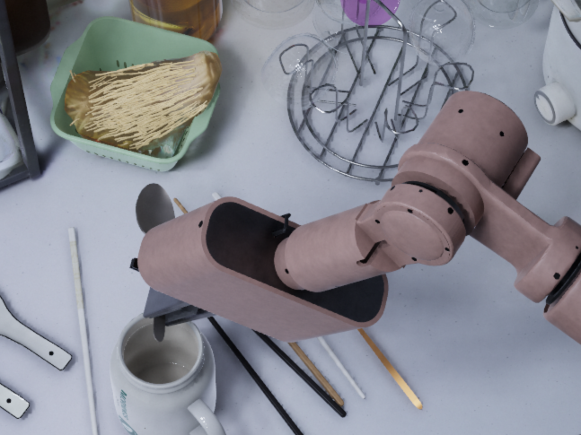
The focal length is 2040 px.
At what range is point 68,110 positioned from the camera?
1.734 m

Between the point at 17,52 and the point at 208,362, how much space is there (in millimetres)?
342

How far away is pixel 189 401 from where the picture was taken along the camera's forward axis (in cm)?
157.2

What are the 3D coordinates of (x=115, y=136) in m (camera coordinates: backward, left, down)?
(-1.734, 0.149, -0.069)

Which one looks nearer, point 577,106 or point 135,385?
point 135,385

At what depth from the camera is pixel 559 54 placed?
1732mm

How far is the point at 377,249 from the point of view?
4.265 feet

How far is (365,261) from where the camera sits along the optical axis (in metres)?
1.327

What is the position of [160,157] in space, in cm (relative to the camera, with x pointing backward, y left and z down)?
(-176.2, 11.2, -5.2)

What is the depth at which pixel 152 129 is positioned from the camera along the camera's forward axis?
173.3 cm

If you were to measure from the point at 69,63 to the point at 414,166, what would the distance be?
55.6cm

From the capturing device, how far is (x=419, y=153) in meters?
1.269

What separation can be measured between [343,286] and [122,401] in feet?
0.865

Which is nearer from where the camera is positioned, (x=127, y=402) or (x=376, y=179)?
(x=127, y=402)

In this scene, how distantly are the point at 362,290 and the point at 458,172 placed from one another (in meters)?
0.180

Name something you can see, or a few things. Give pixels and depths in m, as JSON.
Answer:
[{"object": "white mug", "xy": [165, 381], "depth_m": 1.663}, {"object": "clear goblet", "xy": [312, 55], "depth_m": 1.726}, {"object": "steel wire glass rack", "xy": [401, 25], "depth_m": 1.658}, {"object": "beige enoki mushrooms", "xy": [150, 118], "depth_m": 1.729}]

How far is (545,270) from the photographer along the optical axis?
1.261m

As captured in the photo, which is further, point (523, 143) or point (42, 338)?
point (42, 338)
